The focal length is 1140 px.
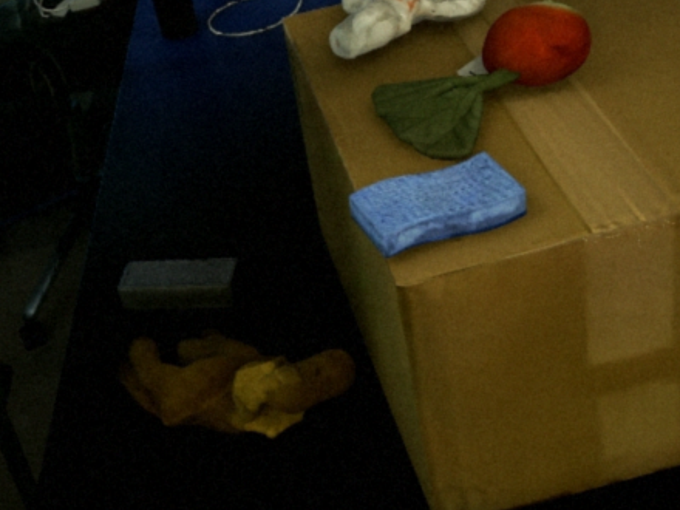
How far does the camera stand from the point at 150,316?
4.002ft

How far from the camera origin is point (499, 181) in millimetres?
819

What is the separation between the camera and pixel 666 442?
93.1cm

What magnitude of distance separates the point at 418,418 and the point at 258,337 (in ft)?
1.114

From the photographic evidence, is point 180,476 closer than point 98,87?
Yes

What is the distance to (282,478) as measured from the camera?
3.305ft

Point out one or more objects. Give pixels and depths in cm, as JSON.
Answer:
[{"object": "brown plush toy", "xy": [258, 401], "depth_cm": 100.7}, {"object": "grey block", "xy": [192, 283], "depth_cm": 120.4}, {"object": "plush radish", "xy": [422, 105], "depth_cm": 93.6}, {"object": "blue sponge", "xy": [490, 192], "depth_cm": 81.0}]

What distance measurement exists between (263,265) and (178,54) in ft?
1.905

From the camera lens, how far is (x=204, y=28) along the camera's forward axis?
1.787 m

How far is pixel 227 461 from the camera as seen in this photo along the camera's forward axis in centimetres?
103.3

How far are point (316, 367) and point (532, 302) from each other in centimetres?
29.1

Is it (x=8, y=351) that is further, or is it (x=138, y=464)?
(x=8, y=351)

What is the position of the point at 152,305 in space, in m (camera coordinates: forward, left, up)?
(1.221, 0.200, -0.053)

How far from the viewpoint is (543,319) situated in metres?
0.823

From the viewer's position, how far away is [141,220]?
1.372 meters

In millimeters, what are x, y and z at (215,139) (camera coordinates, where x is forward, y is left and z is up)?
(1501, 164, 152)

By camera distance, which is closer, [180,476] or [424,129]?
[424,129]

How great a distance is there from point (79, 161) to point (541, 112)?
178.8 cm
